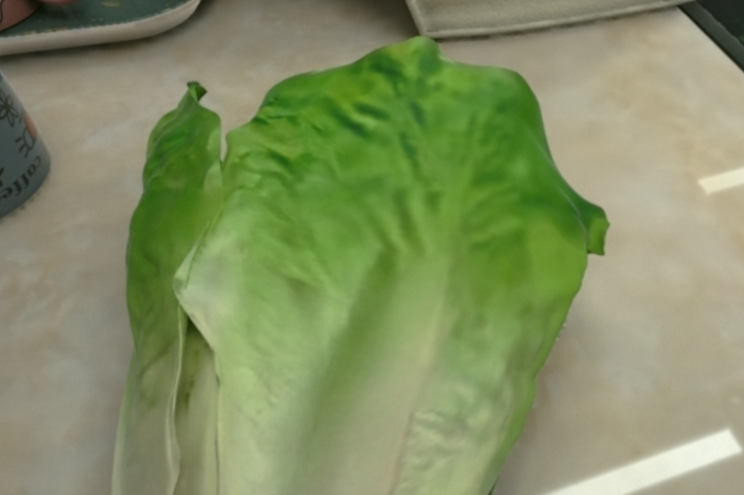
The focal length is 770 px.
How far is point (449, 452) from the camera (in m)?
0.18
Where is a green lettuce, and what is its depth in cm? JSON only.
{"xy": [273, 311], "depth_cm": 18.3}
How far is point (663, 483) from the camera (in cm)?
24.0
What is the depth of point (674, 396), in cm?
26.2
